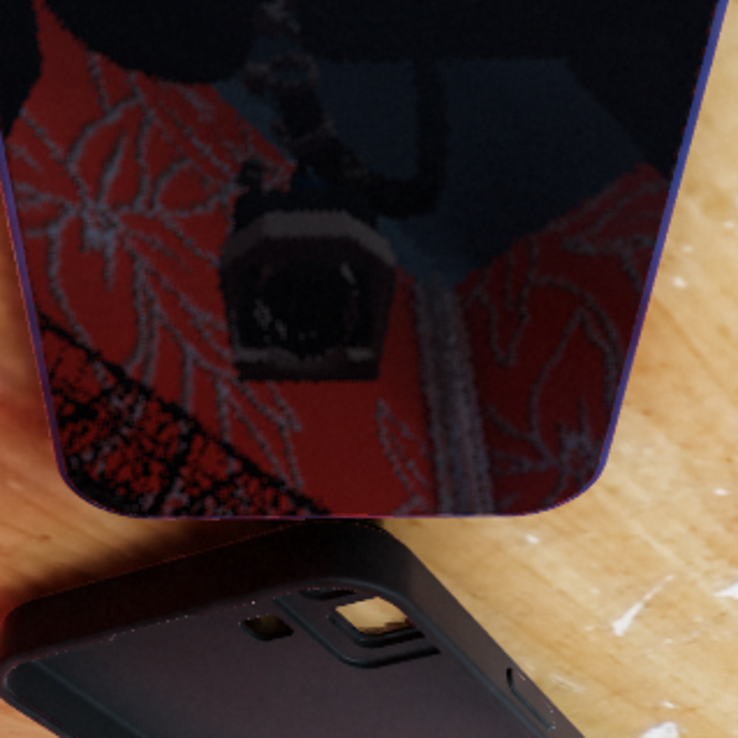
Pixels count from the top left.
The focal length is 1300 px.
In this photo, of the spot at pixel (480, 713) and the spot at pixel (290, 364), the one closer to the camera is the spot at pixel (290, 364).
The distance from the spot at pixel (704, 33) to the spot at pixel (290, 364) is 2.4 inches.
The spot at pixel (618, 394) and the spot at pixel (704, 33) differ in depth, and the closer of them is the spot at pixel (704, 33).
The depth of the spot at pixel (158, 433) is 6.5 inches.
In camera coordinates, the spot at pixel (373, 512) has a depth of 7.0 inches.
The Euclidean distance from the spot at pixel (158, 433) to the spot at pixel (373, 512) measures 1.3 inches.
